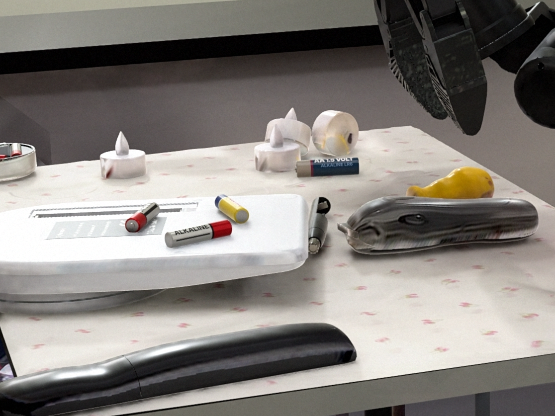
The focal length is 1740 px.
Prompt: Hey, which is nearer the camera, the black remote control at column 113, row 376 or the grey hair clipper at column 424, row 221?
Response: It looks like the black remote control is nearer.

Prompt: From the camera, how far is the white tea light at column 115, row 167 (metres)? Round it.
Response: About 1.4 m.

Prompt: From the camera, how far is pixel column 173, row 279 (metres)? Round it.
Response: Looks like 1.0 m.

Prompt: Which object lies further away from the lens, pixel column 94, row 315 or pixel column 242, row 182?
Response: Pixel column 242, row 182 lies farther out.

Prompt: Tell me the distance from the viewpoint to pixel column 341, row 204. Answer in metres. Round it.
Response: It's 1.3 m away.

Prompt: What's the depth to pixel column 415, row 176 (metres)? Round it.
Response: Close to 1.4 m.

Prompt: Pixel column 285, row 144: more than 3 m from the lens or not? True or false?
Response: False.

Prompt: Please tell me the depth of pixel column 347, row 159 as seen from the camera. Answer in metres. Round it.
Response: That's 1.4 m.

